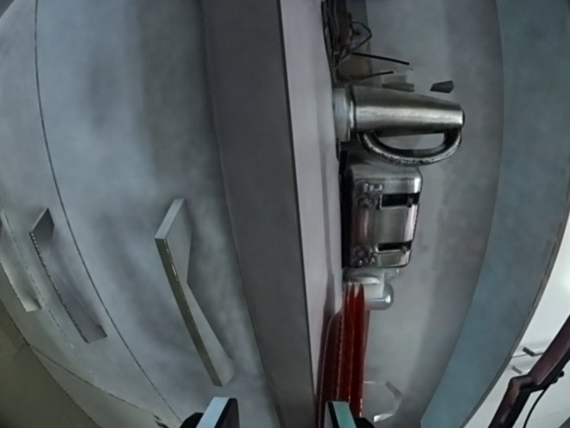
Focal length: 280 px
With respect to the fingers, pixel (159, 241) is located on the left.
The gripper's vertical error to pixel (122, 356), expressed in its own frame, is 8.5 centimeters down.
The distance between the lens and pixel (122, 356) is 29.2 centimeters.
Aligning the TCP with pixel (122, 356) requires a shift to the left.
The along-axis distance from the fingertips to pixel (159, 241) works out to 6.3 centimeters.
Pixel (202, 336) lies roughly 12.1 centimeters from the fingertips.
